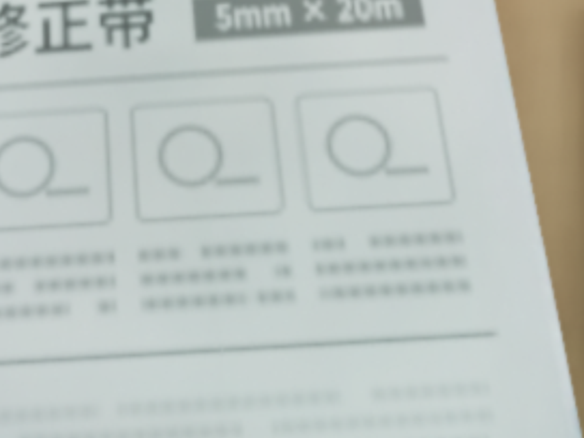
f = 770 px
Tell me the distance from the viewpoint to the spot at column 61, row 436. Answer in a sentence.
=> The camera sees the spot at column 61, row 436 at a depth of 9.3cm.
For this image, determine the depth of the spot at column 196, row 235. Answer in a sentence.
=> The spot at column 196, row 235 sits 10.2cm from the camera.
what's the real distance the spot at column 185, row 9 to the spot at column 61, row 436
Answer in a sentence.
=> A string stretched from the spot at column 185, row 9 to the spot at column 61, row 436 would measure 6.1cm.
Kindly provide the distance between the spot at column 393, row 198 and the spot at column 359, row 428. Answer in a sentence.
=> The Euclidean distance from the spot at column 393, row 198 to the spot at column 359, row 428 measures 3.0cm.
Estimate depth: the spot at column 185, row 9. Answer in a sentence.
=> By my estimate, the spot at column 185, row 9 is 11.0cm from the camera.
